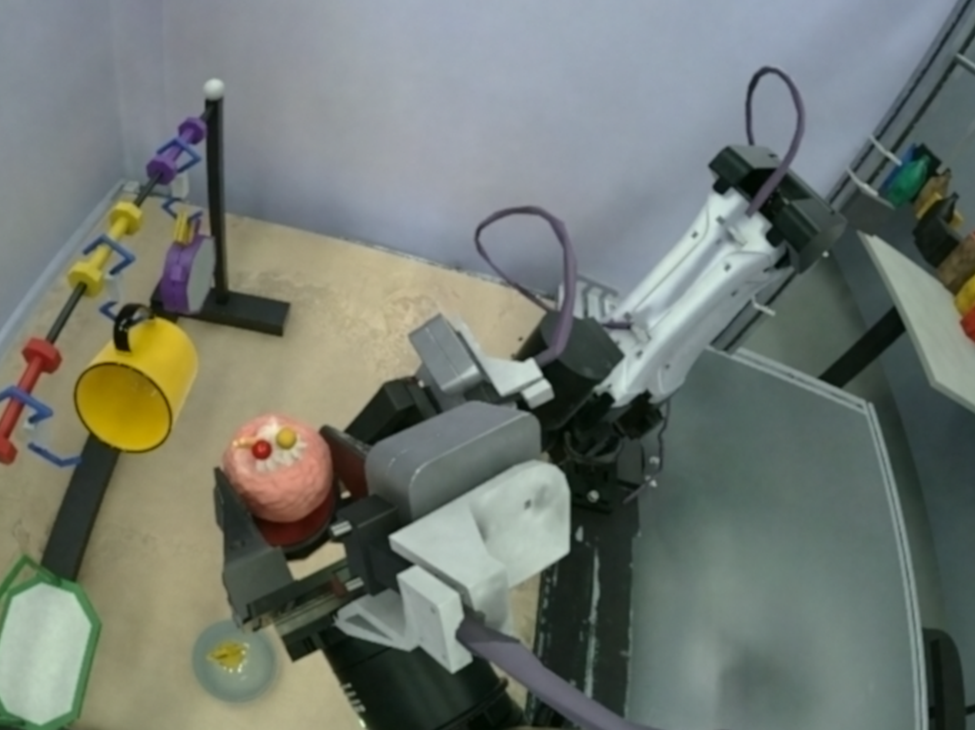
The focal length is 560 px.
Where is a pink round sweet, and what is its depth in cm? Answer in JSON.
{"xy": [266, 457], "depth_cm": 24.5}
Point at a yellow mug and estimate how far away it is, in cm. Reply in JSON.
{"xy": [120, 413], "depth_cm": 45.7}
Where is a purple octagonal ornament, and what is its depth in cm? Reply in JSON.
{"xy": [189, 247], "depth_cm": 48.4}
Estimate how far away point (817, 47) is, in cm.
45.6
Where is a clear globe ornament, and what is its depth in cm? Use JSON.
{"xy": [239, 666], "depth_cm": 41.0}
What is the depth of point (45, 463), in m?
0.531
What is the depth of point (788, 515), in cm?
70.4
